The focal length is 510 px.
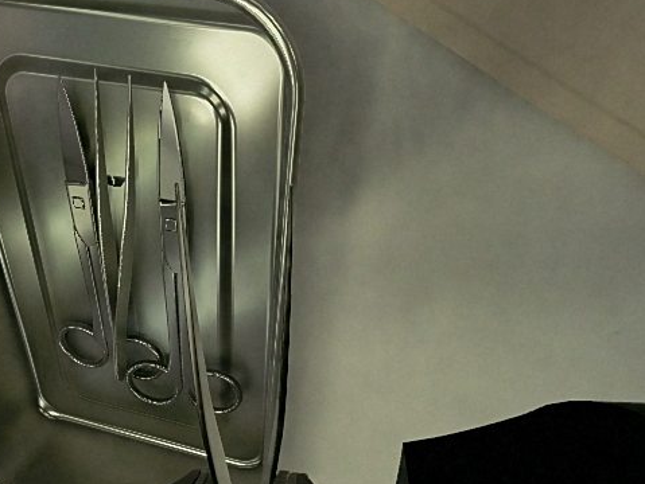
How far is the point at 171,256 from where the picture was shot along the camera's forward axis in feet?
0.634

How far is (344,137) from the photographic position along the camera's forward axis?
17.1 cm

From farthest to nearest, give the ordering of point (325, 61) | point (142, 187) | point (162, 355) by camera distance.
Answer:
point (162, 355)
point (142, 187)
point (325, 61)

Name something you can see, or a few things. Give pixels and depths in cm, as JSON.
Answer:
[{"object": "silver tweezers", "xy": [214, 444], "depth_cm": 10.2}]

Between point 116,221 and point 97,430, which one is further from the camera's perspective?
point 97,430

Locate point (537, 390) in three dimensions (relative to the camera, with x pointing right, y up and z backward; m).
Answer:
(0.084, -0.059, -0.204)

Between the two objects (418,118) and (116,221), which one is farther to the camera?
(116,221)

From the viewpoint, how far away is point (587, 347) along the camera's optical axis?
0.191 m

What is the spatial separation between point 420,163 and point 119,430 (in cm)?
21.6

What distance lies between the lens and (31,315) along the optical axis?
0.238 meters

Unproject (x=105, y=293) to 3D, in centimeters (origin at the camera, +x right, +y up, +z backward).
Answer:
(-9.3, -2.2, -21.1)

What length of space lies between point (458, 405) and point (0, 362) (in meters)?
0.219

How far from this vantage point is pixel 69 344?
0.239 metres

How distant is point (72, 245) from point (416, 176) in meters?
0.144

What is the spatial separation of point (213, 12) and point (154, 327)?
0.134 meters

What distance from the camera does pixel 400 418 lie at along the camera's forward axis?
225 millimetres

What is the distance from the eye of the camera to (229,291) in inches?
8.15

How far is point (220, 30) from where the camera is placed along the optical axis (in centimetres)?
16.0
